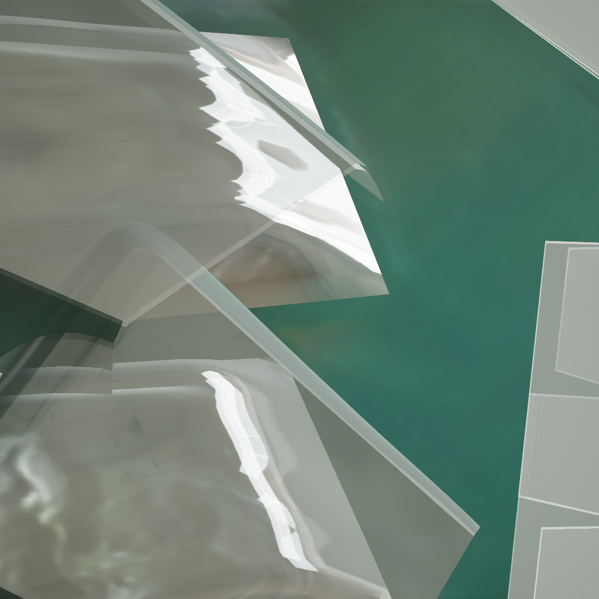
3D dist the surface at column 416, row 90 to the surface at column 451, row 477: 24.4cm
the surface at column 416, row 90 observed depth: 114.9cm
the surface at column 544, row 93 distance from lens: 114.8cm
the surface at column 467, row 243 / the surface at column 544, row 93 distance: 11.0cm
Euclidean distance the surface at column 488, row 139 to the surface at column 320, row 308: 15.0cm
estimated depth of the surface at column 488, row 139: 114.0cm
